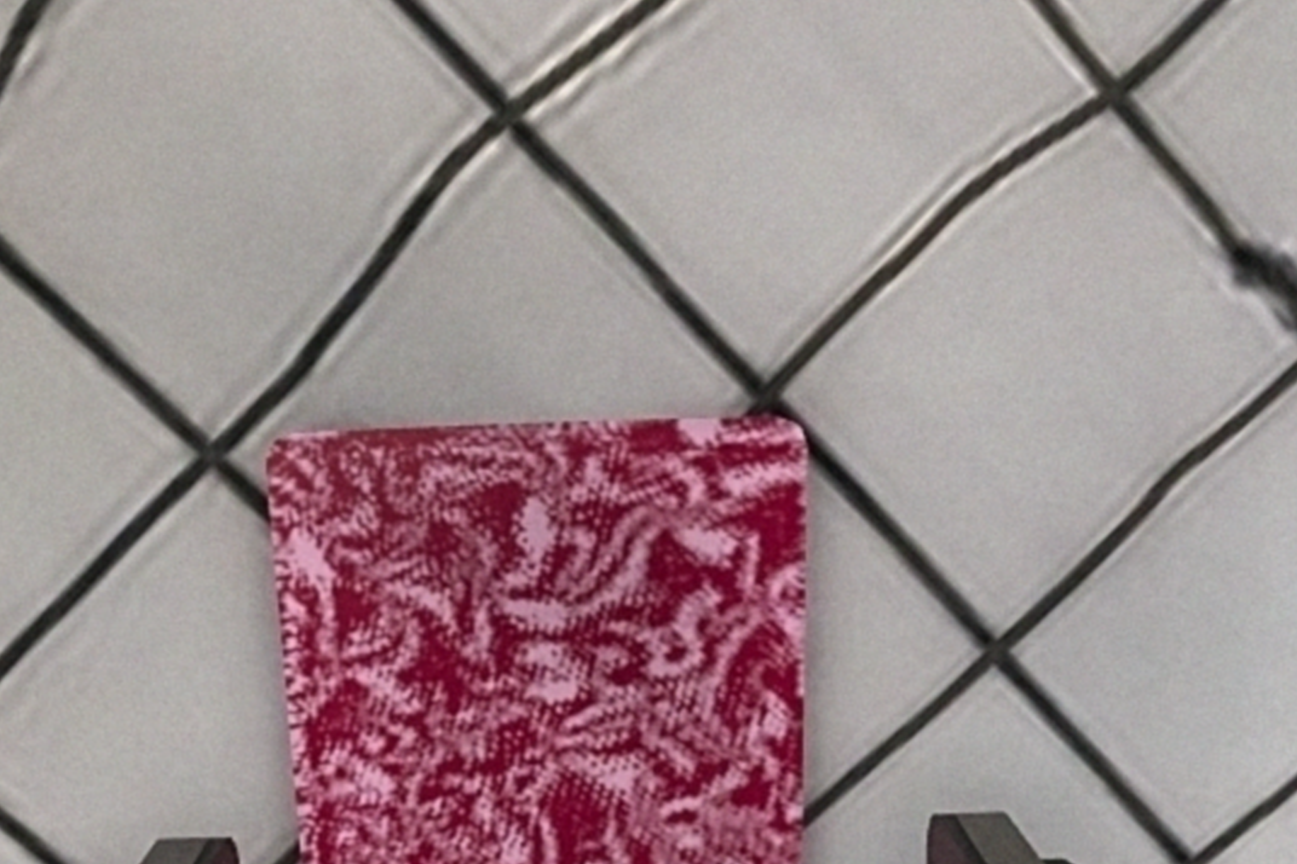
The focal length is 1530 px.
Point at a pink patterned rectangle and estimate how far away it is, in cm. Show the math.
Position in the image: (615, 850)
Edge pixels: (295, 792), (803, 767)
Size in the image = √((803 − 295)² + (792 − 767)²) = 509 px
True size ≈ 5.8 cm
Distance = focal length × true size / size in the image = 1530 × 5.8 / 509 = 17.4 cm
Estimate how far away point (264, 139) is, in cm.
15.6
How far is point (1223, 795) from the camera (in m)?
0.182
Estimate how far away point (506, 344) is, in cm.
16.3
